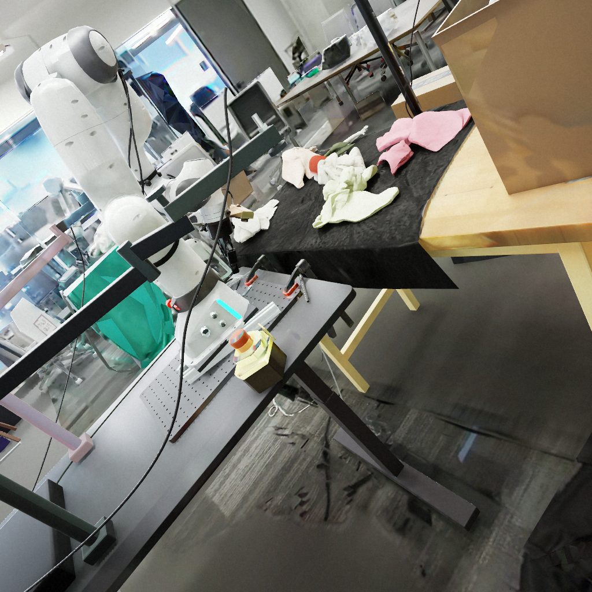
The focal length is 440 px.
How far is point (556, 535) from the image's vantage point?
45.19 inches

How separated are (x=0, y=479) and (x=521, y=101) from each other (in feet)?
3.416

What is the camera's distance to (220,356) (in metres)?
1.051

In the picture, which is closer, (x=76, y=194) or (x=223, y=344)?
(x=223, y=344)

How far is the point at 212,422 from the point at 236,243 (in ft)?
2.606

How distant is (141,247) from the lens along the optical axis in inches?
24.99

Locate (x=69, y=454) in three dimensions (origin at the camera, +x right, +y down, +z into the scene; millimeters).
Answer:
(-600, 419, 1165)

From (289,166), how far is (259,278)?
0.544 metres

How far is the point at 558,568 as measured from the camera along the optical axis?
110.7 centimetres

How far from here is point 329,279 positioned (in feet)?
3.982

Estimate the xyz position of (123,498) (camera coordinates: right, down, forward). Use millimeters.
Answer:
(-364, 426, 927)

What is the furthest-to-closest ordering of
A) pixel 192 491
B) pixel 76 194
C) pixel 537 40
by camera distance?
pixel 76 194
pixel 192 491
pixel 537 40

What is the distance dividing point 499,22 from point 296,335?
2.135ft

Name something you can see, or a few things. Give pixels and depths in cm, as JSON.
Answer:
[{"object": "light yellow green cloth", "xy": [340, 203], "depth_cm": 116.7}, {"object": "white cloth", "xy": [258, 222], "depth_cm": 146.8}, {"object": "emergency stop button", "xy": [248, 355], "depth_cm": 86.0}, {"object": "pink cloth", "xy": [434, 131], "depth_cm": 114.3}]

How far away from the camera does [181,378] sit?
64.9 centimetres

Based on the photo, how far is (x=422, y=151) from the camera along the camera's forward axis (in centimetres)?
116.8

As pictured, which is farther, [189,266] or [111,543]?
[189,266]

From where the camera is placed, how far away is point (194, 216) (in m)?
1.299
